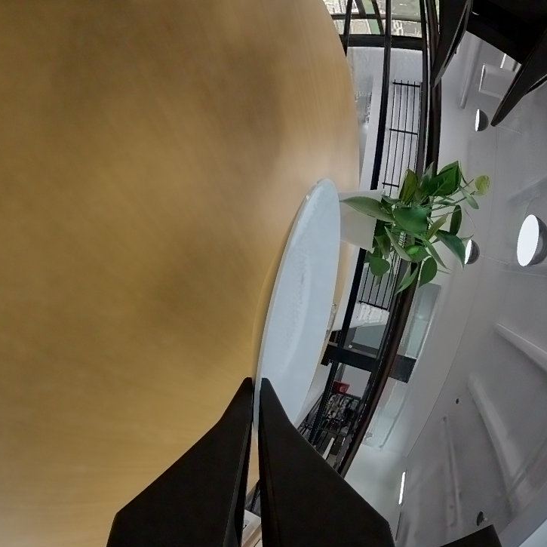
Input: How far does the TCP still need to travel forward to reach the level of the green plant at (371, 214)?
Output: 0.273 meters
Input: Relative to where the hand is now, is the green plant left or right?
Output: Right
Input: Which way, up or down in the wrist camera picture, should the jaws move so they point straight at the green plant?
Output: Up
